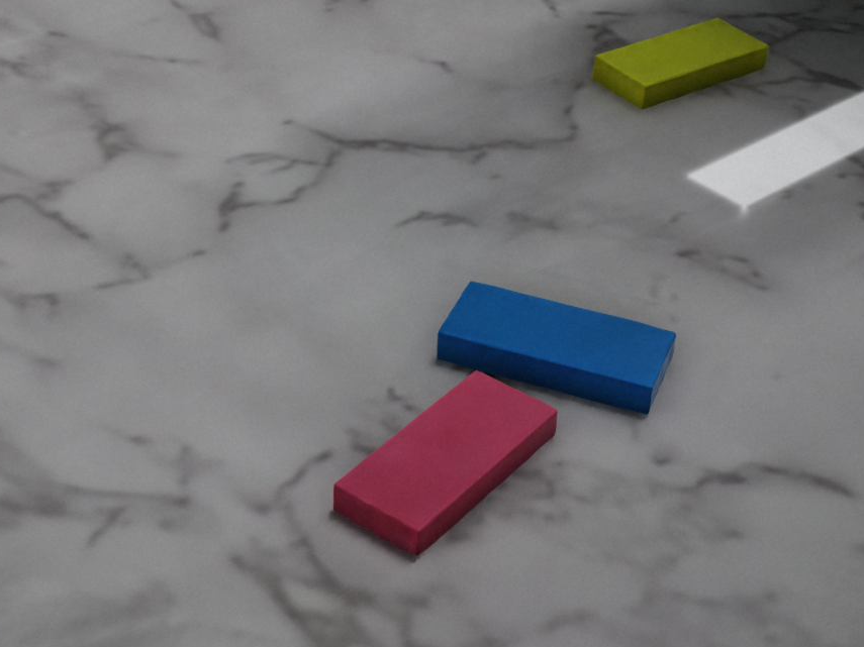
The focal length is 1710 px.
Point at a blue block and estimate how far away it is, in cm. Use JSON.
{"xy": [555, 337], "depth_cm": 33.3}
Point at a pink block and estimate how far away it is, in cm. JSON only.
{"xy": [434, 459], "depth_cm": 30.2}
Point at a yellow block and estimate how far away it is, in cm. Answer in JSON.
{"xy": [686, 57], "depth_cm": 43.4}
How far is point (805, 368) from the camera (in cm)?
33.8
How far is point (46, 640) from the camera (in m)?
0.273
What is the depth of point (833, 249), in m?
0.374
